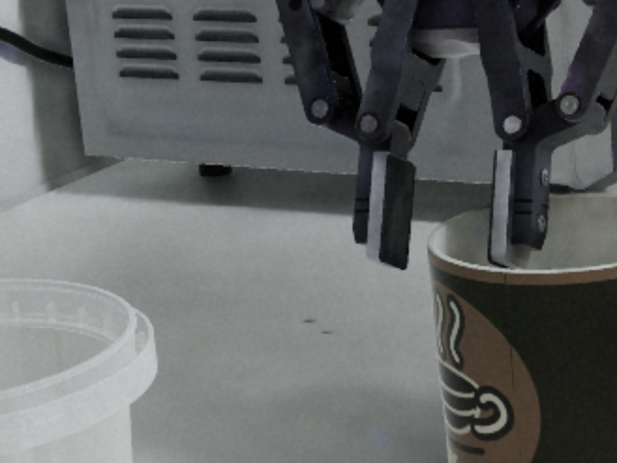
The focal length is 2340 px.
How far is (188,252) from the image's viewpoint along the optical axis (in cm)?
109.9

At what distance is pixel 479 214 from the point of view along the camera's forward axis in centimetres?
78.3

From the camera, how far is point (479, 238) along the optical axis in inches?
30.88

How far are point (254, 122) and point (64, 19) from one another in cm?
15.5

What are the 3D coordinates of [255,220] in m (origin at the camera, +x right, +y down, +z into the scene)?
(-0.026, -0.005, 1.142)

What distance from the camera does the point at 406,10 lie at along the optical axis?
2.529 ft

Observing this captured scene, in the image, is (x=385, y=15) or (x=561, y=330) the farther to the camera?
(x=385, y=15)

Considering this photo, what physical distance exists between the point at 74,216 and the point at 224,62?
0.114 metres

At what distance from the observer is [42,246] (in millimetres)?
1134

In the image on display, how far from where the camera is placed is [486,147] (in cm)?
107.9

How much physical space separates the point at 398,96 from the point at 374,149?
19 mm

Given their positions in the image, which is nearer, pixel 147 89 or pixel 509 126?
pixel 509 126

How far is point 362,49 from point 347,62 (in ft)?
0.967

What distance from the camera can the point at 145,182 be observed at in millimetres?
1235

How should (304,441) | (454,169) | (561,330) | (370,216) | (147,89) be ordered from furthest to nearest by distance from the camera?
(147,89) > (454,169) > (304,441) > (370,216) > (561,330)

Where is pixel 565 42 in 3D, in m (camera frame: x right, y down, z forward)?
(0.114, -0.084, 1.042)

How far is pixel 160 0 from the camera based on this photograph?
3.789 feet
